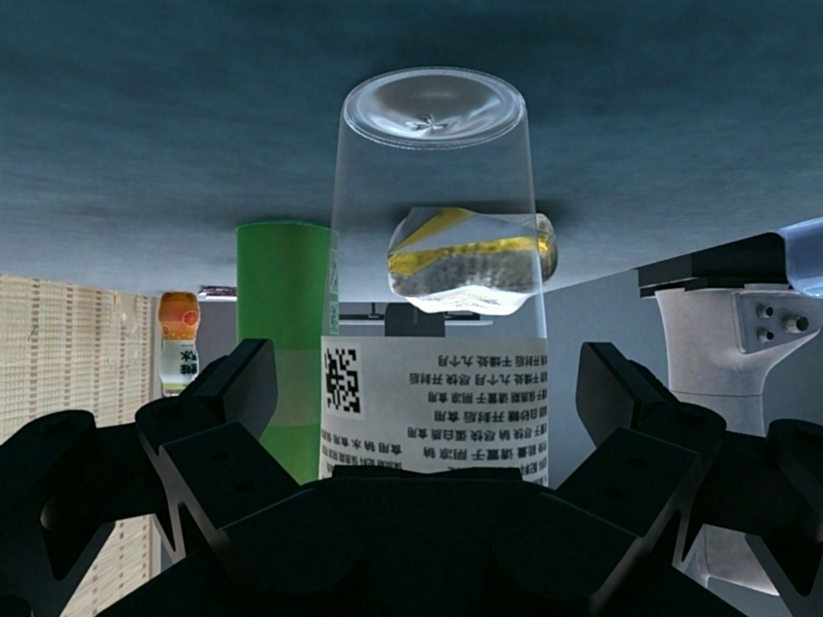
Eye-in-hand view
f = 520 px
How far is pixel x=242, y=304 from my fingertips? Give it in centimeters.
20.1
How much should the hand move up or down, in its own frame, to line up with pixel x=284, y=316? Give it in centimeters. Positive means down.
3.8
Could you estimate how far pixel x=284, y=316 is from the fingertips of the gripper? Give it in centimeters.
17.8
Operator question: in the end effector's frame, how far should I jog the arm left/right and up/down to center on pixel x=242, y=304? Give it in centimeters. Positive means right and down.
-11.3, 3.4
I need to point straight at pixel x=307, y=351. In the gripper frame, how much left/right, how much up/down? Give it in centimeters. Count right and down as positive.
-7.1, 5.9
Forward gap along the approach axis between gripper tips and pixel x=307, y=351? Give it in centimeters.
15.0
